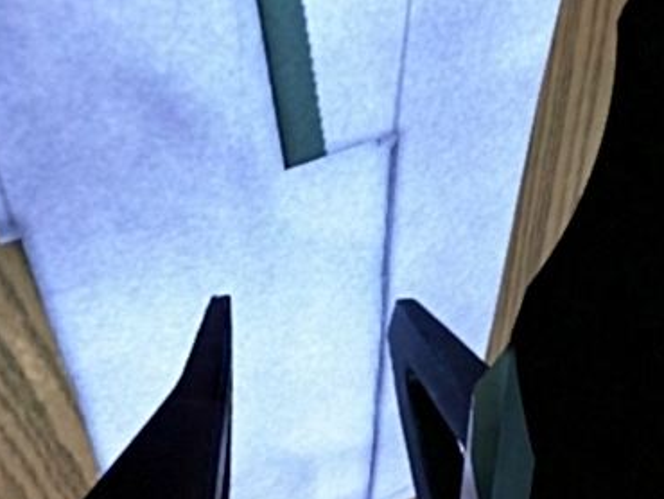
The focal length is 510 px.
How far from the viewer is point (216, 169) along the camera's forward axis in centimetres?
17.2

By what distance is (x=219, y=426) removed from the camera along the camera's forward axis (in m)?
0.073

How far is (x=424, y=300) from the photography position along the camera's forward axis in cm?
28.0

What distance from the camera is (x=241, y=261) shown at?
0.670 ft

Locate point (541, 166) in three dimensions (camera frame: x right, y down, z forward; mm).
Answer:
(104, -48, 288)

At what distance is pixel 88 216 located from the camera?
15.4cm

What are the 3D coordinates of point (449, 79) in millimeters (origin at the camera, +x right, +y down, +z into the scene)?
(44, -70, 208)

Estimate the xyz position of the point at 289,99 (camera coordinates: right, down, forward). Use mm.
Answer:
(-17, -54, 171)

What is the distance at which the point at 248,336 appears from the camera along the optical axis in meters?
0.231

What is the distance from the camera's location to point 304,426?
0.291 metres

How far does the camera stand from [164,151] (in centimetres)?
15.7

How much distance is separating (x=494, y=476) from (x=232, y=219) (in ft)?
0.579

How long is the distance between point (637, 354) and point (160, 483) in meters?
0.059

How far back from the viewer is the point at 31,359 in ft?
0.599
